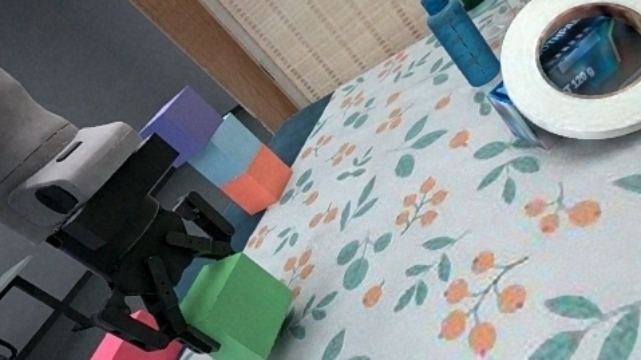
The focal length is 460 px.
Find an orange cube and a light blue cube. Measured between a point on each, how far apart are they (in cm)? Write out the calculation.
Orange cube: at (254, 198), depth ≈ 71.9 cm
Light blue cube: at (220, 162), depth ≈ 67.9 cm
Difference in the image plane ≈ 7.0 cm
Depth difference = 71.9 - 67.9 = 4.0 cm
Distance = √(difference in the image plane² + depth difference²) = √(7.0² + 4.0²) = 8.1 cm
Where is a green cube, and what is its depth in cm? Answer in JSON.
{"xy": [233, 296], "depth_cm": 40.4}
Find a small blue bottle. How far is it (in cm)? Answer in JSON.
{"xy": [455, 23], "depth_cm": 49.3}
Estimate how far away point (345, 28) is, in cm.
92.2
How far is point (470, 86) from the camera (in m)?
0.55
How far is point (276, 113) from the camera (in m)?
1.16
